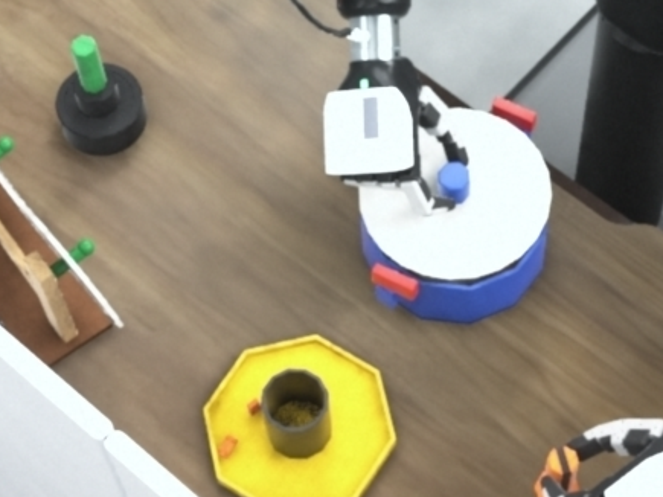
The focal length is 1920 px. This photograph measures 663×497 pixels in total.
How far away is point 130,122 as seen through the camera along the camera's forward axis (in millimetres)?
2003

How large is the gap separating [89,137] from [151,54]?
0.470 ft

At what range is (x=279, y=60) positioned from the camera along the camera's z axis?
6.813ft

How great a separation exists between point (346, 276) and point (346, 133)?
0.726 feet

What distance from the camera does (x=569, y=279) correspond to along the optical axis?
1946 millimetres

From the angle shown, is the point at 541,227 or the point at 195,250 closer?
the point at 541,227

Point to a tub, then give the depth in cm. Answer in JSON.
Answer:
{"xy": [493, 294], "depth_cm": 188.8}

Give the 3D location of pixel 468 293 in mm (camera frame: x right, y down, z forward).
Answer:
(133, 43, 1863)

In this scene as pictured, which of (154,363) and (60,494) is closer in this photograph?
(60,494)

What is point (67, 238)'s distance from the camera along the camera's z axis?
6.538 feet

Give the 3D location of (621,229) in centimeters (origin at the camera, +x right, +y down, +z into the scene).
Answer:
(29.6, -2.0, 196.9)

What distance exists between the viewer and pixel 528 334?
6.306 ft

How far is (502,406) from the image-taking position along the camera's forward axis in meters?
1.890

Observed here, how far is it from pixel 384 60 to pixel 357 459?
1.281 ft

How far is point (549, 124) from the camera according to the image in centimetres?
264.9

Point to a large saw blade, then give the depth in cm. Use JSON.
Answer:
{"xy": [98, 299], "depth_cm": 180.0}

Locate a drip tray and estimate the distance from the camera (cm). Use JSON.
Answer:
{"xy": [346, 438], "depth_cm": 187.8}

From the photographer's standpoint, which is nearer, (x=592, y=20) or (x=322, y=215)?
(x=322, y=215)

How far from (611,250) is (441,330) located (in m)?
0.194

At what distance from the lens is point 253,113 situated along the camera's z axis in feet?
6.721
